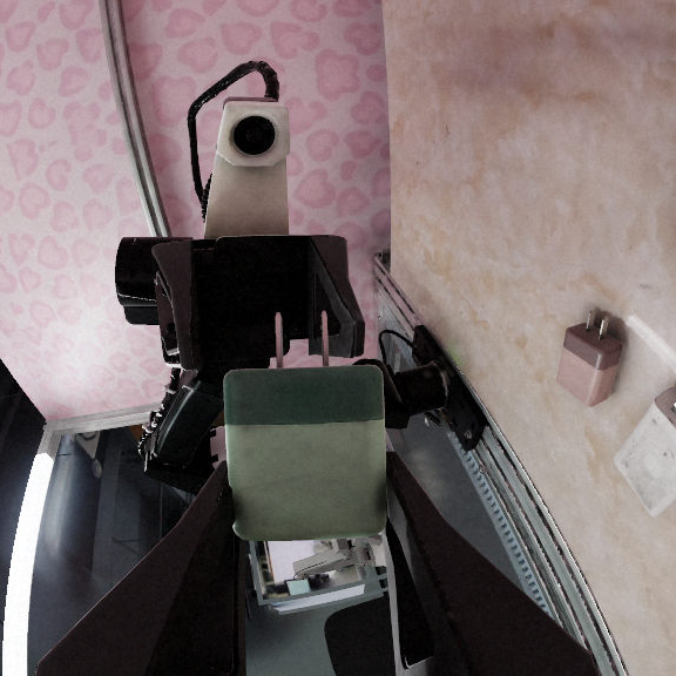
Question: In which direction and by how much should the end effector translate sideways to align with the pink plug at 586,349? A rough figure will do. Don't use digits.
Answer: Right eighteen centimetres

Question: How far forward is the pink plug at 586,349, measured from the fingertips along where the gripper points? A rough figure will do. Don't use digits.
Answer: Eight centimetres

